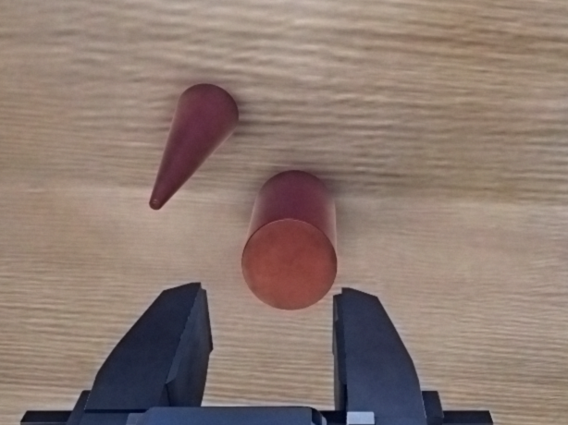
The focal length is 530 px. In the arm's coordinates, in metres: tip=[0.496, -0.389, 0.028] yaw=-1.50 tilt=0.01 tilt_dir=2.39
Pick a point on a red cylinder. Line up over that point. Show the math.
Red cylinder: at (282, 253)
Where the gripper would land: (283, 233)
Error right in the picture ≈ -0.001 m
Error up in the picture ≈ -0.009 m
Picture right, in the arm's axes = (cos(yaw), sin(yaw)) = (cos(-1.50), sin(-1.50)) = (0.071, -0.997)
Picture up, in the arm's axes = (-sin(yaw), cos(yaw)) = (0.997, 0.071)
Move = error right × picture right + error up × picture up = -0.001 × (0.071, -0.997) + (-0.009) × (0.997, 0.071) = (-0.009, 0.000) m
Goal = tip + move = (0.496, -0.389) + (-0.009, 0.000) = (0.487, -0.389) m
Length of the move = √((-0.009)² + 0.000²) = 0.009 m
Lined up already (within 0.02 m)? 0.009 < 0.02, so yes
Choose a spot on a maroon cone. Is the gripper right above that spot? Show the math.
Maroon cone: at (209, 107)
Where the gripper would land: (283, 233)
Error right in the picture ≈ -0.026 m
Error up in the picture ≈ 0.039 m
Picture right, in the arm's axes = (cos(yaw), sin(yaw)) = (cos(-1.50), sin(-1.50)) = (0.071, -0.997)
Picture up, in the arm's axes = (-sin(yaw), cos(yaw)) = (0.997, 0.071)
Move = error right × picture right + error up × picture up = -0.026 × (0.071, -0.997) + 0.039 × (0.997, 0.071) = (0.037, 0.029) m
Goal = tip + move = (0.496, -0.389) + (0.037, 0.029) = (0.533, -0.360) m
Length of the move = √(0.037² + 0.029²) = 0.047 m
Lined up (within 0.02 m)? 0.047 ≥ 0.02, so no
